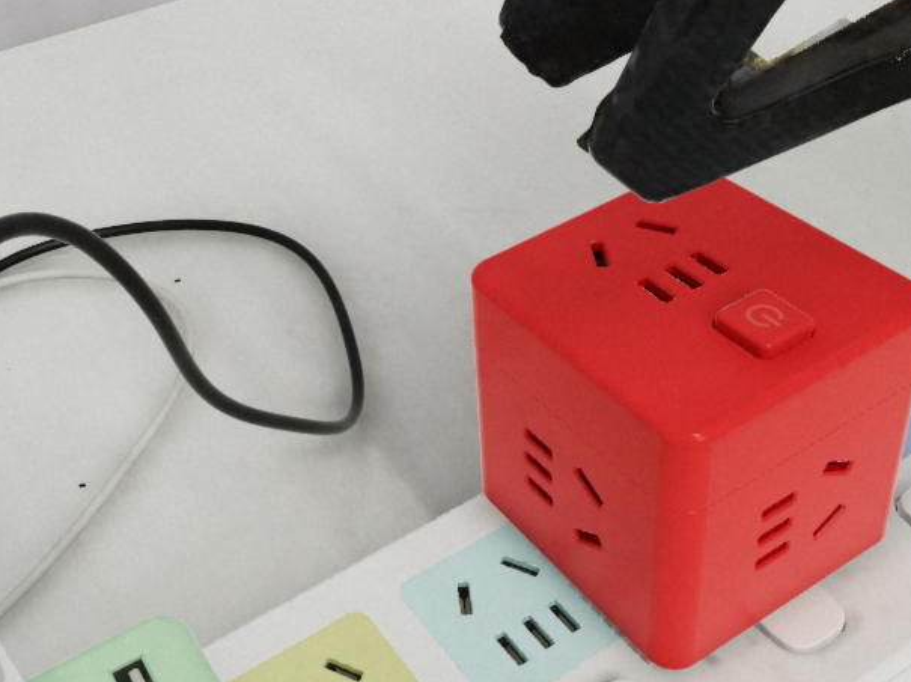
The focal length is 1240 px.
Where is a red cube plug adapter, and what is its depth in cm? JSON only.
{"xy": [681, 387], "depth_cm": 20.1}
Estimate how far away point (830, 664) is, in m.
0.23
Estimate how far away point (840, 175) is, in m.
0.39
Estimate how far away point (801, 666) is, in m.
0.23
